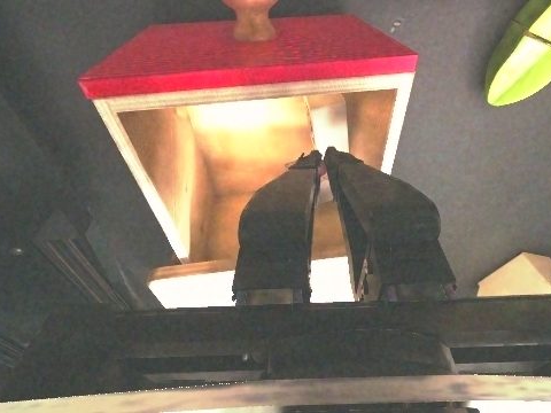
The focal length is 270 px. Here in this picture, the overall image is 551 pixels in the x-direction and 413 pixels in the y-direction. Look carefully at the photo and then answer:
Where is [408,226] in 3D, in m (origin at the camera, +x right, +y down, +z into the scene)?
(0.037, 0.006, 0.071)

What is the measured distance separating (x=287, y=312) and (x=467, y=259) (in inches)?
16.93

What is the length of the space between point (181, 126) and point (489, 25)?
21.3 centimetres

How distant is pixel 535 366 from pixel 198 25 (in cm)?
20.2

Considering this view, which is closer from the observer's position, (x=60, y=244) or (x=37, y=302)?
(x=60, y=244)

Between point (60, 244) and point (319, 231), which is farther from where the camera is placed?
point (60, 244)

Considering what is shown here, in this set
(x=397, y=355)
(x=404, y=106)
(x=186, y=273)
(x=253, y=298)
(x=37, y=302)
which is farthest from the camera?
(x=37, y=302)

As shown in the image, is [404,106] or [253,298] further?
[404,106]

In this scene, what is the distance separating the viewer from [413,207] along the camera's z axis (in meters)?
0.072

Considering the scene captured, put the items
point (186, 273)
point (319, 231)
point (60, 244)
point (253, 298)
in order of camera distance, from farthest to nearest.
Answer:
point (60, 244)
point (319, 231)
point (186, 273)
point (253, 298)

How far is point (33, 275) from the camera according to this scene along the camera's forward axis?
1.064 ft

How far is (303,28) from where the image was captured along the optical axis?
13.2 centimetres

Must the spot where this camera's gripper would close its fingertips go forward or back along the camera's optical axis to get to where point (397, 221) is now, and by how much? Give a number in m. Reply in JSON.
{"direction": "back", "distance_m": 0.074}

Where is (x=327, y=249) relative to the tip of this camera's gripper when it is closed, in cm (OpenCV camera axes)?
(0.5, 5.4, 0.9)

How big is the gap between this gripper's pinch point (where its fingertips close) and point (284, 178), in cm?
4.8

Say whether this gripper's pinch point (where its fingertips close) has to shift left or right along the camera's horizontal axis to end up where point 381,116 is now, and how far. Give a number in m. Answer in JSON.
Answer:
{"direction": "right", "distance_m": 0.022}

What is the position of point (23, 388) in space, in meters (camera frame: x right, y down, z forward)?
(-0.052, 0.039, 0.065)

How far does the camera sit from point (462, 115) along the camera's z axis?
0.691 feet

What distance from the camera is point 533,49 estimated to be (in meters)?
0.147

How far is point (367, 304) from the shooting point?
0.224ft

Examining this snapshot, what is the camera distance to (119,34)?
168mm

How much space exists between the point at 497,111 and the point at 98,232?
1.244 feet

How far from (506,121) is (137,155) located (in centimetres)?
28.4

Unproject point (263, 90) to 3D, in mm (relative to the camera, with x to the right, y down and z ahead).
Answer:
(-4, -41, 97)

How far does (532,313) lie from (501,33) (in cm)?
20.8

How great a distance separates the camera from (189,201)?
171 millimetres

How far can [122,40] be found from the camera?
170 millimetres
